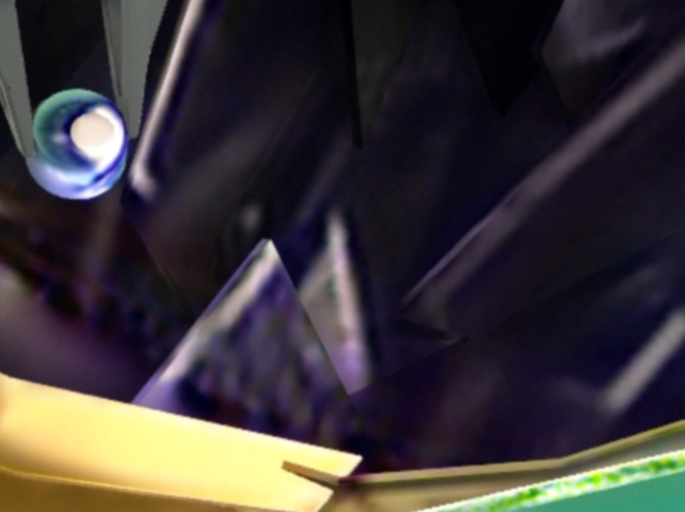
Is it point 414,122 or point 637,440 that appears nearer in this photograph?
point 637,440

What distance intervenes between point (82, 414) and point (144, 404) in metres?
0.208

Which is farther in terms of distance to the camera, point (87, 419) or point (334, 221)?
point (334, 221)

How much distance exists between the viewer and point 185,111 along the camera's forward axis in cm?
179.1

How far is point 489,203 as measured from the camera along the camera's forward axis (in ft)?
6.010

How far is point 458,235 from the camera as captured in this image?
182.6 centimetres

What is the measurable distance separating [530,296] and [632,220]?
64 millimetres

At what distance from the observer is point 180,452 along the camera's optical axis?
1477 millimetres

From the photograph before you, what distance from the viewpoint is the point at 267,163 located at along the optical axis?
1822 millimetres

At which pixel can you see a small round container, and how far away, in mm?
(72, 124), 1389 mm

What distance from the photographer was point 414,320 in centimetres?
178.7

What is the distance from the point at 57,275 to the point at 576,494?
457mm

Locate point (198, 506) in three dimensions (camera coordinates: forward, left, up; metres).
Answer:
(1.526, 0.056, -0.098)

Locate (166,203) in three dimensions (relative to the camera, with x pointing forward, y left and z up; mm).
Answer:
(1780, 80, 24)

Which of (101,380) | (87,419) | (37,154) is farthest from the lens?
(101,380)

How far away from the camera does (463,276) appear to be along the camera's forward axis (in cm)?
179.8

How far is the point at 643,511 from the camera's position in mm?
1391

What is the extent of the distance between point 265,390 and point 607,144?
0.702ft
